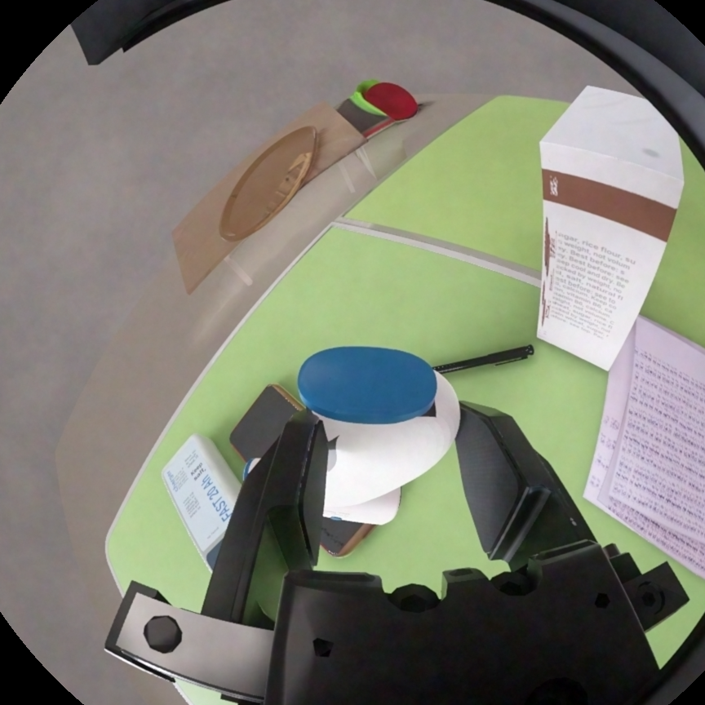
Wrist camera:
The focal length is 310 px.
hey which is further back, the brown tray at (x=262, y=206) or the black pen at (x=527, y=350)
The brown tray.

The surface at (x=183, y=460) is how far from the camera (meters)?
0.275 meters.

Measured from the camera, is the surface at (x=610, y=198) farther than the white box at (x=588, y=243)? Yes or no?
No.

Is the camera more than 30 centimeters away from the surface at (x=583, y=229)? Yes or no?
No.

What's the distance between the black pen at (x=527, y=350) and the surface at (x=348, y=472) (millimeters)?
186 millimeters.

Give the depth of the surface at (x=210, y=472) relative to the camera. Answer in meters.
0.256 meters.

